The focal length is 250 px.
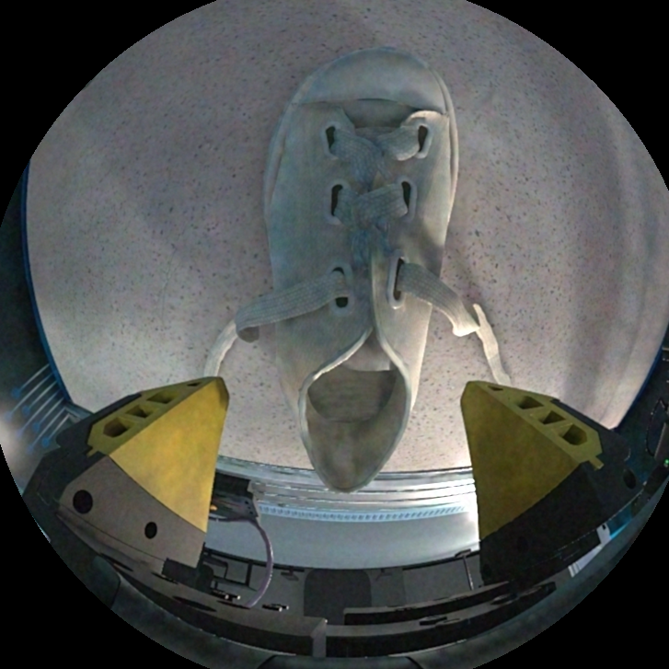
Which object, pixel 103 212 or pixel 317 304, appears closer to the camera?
pixel 317 304

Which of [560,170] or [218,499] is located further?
[218,499]

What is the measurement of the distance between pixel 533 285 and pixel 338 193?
175mm

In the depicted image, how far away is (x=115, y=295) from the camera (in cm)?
16.2

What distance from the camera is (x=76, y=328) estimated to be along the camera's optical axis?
17.8 centimetres

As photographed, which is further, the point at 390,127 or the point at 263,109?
the point at 263,109

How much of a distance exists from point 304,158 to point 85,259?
0.786 feet

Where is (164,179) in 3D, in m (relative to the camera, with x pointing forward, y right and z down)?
(0.124, -0.124, -0.112)

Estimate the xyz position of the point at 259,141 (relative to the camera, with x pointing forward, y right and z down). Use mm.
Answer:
(118, -49, -122)

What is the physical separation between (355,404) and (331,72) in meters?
0.192

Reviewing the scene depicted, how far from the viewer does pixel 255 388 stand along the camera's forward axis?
199 millimetres

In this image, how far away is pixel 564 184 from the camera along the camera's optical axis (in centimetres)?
11.1

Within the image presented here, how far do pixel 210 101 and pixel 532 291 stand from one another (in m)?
0.284

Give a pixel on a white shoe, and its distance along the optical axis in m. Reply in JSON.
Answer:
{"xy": [391, 110], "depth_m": 0.073}

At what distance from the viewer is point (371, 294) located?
7.4 cm

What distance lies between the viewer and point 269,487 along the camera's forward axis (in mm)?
272

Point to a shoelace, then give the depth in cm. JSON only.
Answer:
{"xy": [454, 308], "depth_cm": 9.1}

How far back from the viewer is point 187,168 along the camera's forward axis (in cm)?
12.2

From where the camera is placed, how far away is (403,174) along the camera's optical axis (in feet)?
0.256
